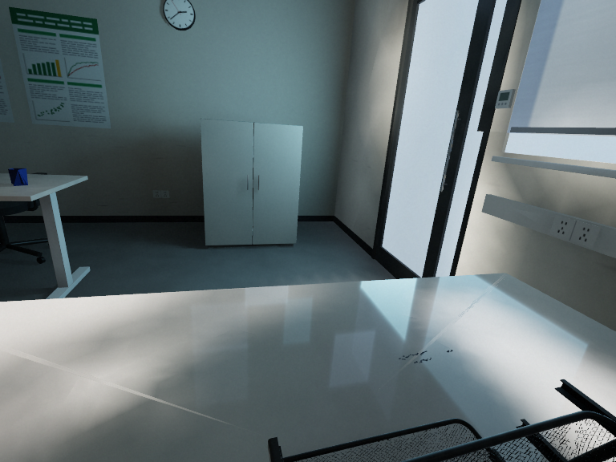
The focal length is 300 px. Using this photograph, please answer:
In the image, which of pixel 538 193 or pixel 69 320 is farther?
pixel 538 193

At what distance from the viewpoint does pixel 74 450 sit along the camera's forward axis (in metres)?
0.406

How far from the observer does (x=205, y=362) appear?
57.1cm

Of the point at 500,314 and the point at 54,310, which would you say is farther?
the point at 500,314

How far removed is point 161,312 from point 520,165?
1.668 meters

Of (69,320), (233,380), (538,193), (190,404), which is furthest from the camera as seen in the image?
(538,193)

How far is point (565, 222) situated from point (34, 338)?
1757 mm

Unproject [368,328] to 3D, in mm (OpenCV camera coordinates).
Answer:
(140, 225, 704)

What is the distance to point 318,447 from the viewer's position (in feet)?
1.417

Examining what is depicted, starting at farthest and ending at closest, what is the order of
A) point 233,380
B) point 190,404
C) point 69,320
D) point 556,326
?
1. point 556,326
2. point 69,320
3. point 233,380
4. point 190,404

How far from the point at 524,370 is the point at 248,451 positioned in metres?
0.548

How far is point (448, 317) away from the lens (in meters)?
0.771

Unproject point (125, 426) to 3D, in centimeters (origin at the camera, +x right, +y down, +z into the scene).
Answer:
(-26.5, 28.3, 44.2)

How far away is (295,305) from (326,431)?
34.1 cm

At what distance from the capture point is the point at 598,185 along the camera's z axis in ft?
3.861

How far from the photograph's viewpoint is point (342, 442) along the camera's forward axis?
44.1 cm

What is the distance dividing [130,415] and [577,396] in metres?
0.557

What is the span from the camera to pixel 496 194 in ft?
5.338

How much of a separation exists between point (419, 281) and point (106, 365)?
82.1cm

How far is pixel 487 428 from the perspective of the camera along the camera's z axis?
0.478 meters

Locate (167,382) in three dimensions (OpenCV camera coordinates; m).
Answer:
(-0.241, 0.259, 0.521)

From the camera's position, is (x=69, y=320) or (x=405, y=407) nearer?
(x=405, y=407)

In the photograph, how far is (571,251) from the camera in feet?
4.180
